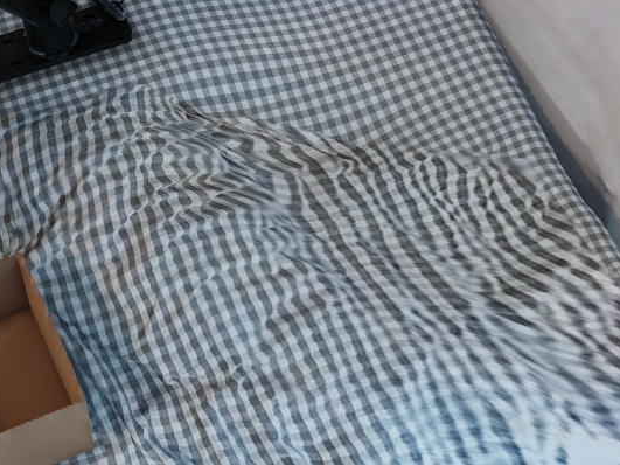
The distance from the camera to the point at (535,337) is 5.5 ft.
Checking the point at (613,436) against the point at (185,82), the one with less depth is the point at (613,436).
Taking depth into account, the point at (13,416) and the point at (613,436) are 2.2 ft apart.
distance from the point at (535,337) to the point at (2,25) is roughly 2.6 ft
